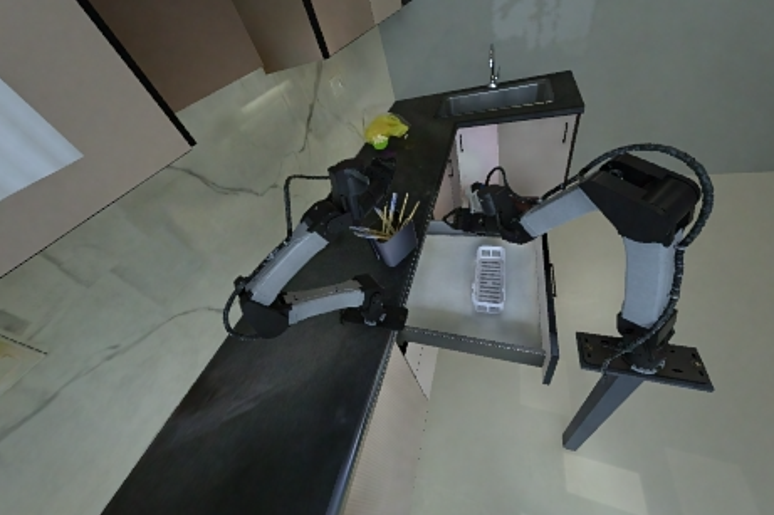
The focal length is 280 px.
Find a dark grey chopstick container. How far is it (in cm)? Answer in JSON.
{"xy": [385, 250], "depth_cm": 90.9}
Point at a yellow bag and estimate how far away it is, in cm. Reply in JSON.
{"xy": [387, 119], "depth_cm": 182.6}
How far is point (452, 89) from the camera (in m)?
2.065
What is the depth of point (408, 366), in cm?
103.4
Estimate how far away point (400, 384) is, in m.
0.952
